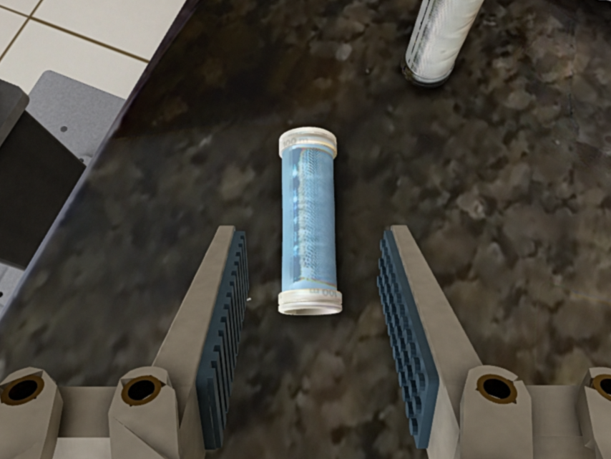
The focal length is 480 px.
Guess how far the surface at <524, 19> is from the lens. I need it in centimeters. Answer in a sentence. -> From the viewpoint of this photo, the surface at <524, 19> is 19.9cm away.
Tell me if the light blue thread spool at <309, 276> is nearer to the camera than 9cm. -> No.
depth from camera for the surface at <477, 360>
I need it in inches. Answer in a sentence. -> Looking through the camera, the surface at <477, 360> is about 3.5in away.
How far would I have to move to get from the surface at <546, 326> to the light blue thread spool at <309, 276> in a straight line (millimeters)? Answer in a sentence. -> The segment joining the surface at <546, 326> and the light blue thread spool at <309, 276> has a length of 84mm.
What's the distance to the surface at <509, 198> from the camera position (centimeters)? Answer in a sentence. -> Looking through the camera, the surface at <509, 198> is about 17.8cm away.
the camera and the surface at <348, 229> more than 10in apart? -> No.
